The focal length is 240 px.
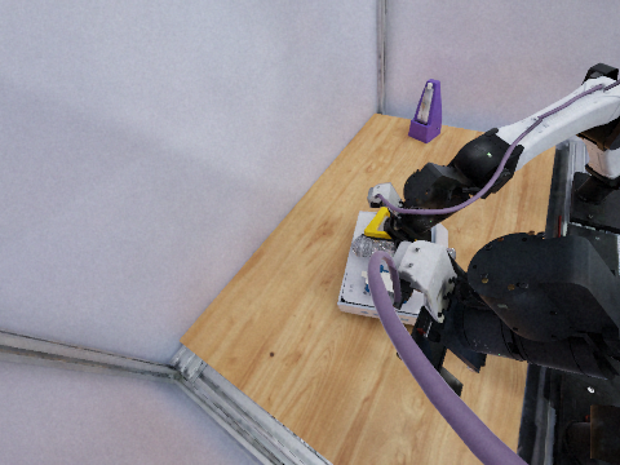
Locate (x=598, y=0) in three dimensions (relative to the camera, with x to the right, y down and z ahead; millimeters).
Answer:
(742, -593, 506)

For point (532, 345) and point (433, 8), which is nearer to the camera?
point (532, 345)

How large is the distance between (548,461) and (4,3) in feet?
3.092

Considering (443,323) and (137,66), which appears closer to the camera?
(443,323)

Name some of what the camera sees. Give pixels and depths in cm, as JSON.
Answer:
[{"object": "purple metronome", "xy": [432, 102], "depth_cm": 78.7}]

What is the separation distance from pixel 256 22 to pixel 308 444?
2.754 ft

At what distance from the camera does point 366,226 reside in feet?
2.091

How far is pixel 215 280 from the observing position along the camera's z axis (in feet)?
2.197

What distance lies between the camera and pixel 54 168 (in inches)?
14.86

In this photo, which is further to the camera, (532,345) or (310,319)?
(310,319)

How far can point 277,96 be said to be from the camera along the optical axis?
61.5 cm

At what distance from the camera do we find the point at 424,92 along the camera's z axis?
2.603 ft

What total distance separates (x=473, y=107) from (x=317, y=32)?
2.129 ft

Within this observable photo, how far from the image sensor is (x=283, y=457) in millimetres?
466

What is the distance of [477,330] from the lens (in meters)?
0.206

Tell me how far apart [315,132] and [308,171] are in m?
0.125

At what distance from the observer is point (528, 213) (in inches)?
23.74

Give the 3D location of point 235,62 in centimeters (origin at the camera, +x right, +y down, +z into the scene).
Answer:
(-13.5, -33.6, 50.9)
